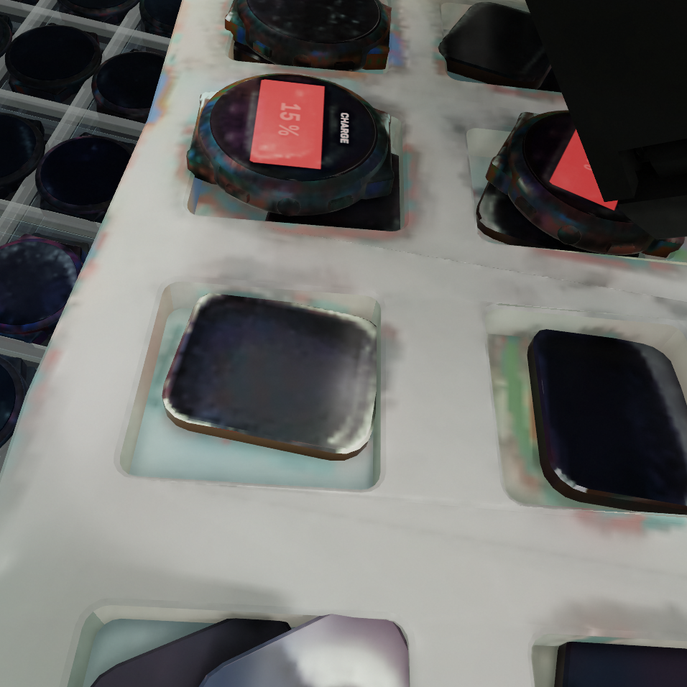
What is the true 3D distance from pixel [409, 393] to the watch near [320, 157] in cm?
Roughly 7.3 cm.
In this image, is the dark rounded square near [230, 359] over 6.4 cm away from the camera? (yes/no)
Yes.
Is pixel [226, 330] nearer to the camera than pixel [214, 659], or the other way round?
It looks like pixel [214, 659] is nearer.
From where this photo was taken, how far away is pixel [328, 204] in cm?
Close to 17.3 cm.
